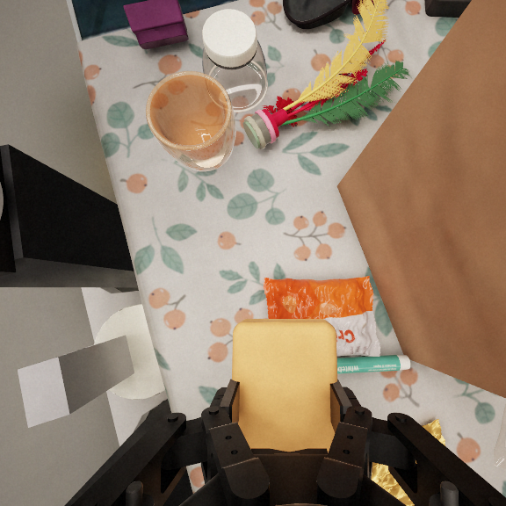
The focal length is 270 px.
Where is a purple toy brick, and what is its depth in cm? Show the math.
Pixel: (160, 25)
Opposite edges: (131, 28), (183, 17)
Apparent size = √((183 − 131)² + (28 − 17)²) = 53 px
Physical size ≈ 6.1 cm
Depth = focal length × physical size ÷ apparent size = 270 × 6.1 ÷ 53 = 31.1 cm
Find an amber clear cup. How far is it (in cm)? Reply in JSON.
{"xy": [182, 122], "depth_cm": 29.9}
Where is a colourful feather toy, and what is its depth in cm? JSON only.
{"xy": [262, 119], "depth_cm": 29.6}
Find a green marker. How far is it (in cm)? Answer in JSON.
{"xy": [404, 363], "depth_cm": 28.7}
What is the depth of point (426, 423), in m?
0.29
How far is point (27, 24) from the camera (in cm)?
113.8
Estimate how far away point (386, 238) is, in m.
0.27
